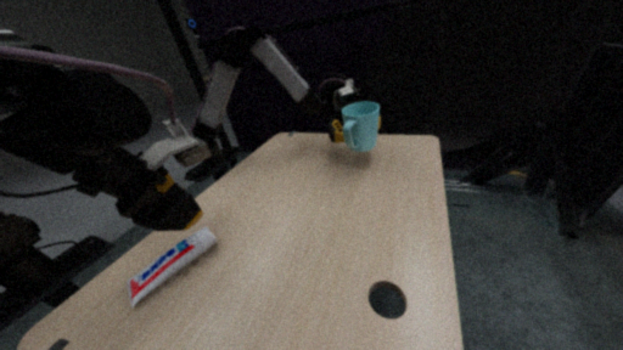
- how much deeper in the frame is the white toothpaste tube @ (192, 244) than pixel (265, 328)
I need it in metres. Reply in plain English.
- That's about 0.102 m.
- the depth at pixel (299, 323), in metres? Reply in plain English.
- 0.282 m or so.
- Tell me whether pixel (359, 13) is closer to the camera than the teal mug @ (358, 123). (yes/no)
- No
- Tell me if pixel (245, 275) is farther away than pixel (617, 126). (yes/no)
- No
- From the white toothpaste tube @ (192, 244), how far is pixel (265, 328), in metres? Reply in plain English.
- ~0.204 m
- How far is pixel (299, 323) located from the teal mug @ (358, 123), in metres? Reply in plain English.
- Around 0.396 m, point to point.
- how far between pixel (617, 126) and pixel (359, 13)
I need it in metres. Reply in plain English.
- Around 1.295 m.
